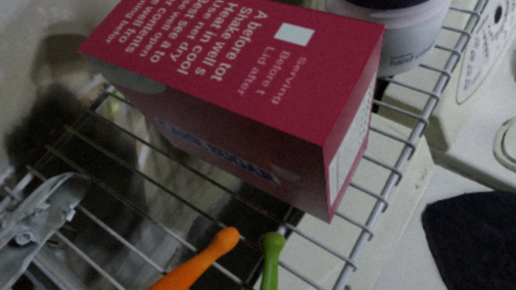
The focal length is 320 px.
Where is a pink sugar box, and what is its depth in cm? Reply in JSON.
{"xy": [264, 117], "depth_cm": 13.2}
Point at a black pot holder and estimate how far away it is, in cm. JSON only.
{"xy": [484, 263], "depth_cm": 45.3}
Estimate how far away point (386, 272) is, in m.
0.485
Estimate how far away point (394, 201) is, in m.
0.469
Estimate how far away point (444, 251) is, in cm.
47.7
